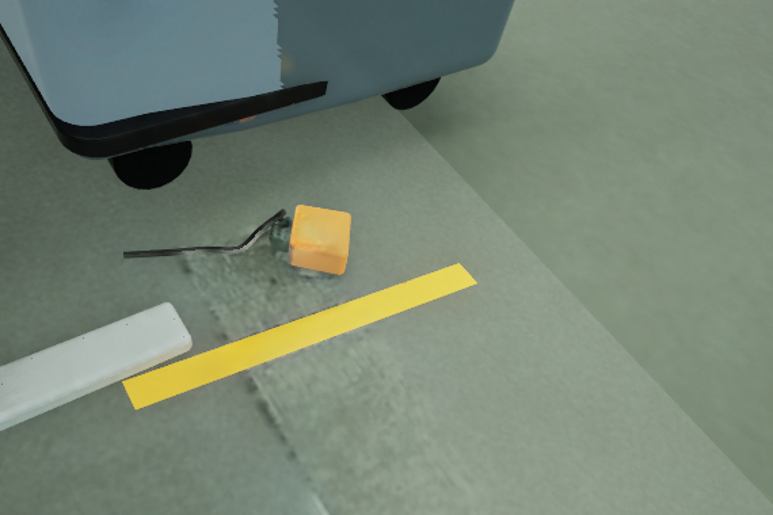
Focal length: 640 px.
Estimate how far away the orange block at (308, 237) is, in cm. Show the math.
Physical span ≈ 11.5 cm
Opposite edges: (270, 231), (348, 244)
Apparent span = √((348 − 270)² + (244 − 231)²) = 79 px
Depth = focal length × physical span ÷ apparent span = 640 × 11.5 ÷ 79 = 93.2 cm
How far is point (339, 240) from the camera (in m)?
0.904
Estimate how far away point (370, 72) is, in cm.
92.8
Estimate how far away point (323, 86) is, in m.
0.901
